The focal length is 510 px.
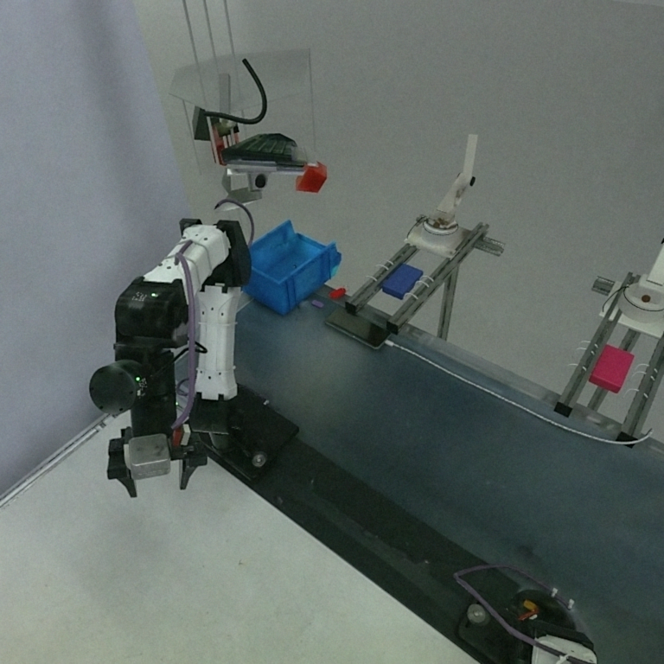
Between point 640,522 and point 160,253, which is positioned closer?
point 640,522

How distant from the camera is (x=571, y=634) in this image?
61.7 cm

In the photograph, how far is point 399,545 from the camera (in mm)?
853

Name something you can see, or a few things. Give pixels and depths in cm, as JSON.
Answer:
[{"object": "phone", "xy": [371, 329], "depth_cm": 119.6}, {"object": "blue parts bin", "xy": [274, 253], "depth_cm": 136.2}]

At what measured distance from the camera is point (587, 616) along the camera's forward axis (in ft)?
2.530

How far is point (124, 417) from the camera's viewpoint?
1059 millimetres

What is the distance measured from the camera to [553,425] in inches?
39.64

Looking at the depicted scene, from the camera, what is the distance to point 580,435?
0.990 metres

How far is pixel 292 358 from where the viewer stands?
1.155 meters

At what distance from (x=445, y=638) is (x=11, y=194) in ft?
3.096

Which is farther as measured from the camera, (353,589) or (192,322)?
(353,589)

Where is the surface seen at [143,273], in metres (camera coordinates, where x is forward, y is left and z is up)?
(1.054, 0.391, 0.121)

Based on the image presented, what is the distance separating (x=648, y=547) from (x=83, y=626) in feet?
3.008

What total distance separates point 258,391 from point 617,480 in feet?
2.345

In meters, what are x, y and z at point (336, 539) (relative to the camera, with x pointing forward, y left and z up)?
(0.865, -0.008, -0.353)

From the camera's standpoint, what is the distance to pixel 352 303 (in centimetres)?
124.6

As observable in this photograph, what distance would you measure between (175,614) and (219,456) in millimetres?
284

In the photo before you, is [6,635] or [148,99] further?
[148,99]
